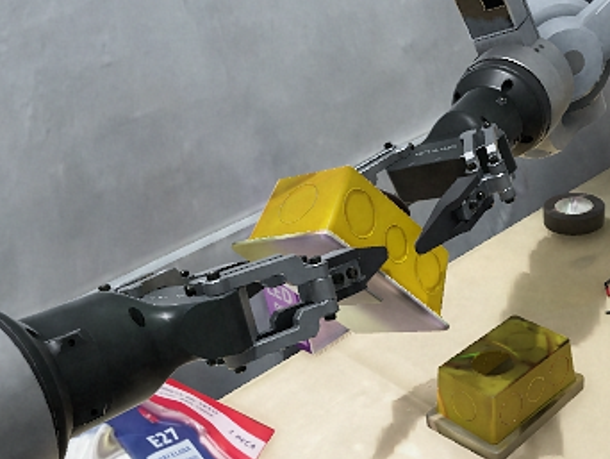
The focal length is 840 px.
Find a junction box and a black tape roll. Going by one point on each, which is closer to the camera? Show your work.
Junction box: at (530, 381), depth ≈ 63.5 cm
Black tape roll: at (568, 220), depth ≈ 89.3 cm
Depths: 63.5 < 89.3
Closer to the camera: junction box
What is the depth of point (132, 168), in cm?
66.3
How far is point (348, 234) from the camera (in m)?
0.41
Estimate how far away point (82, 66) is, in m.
0.61
